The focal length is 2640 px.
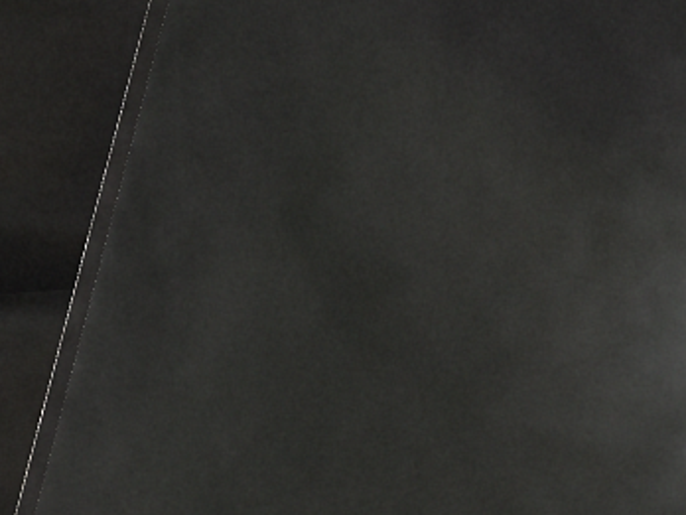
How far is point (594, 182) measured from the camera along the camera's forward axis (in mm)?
383

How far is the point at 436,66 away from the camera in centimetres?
40.9

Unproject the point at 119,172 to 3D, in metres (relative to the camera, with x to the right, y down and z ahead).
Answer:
(-0.039, -0.015, 0.460)

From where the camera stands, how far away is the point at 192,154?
446mm

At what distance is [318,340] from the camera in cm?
41.7

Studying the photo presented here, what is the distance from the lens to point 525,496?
15.02 inches

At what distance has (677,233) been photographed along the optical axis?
0.370 m

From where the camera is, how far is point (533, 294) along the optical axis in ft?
1.270

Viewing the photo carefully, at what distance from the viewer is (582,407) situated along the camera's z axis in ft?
1.237

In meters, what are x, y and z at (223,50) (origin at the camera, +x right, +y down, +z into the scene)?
(-0.020, -0.035, 0.445)

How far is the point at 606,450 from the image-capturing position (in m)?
0.372

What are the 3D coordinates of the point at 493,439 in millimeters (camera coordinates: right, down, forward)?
(22, 27, 388)
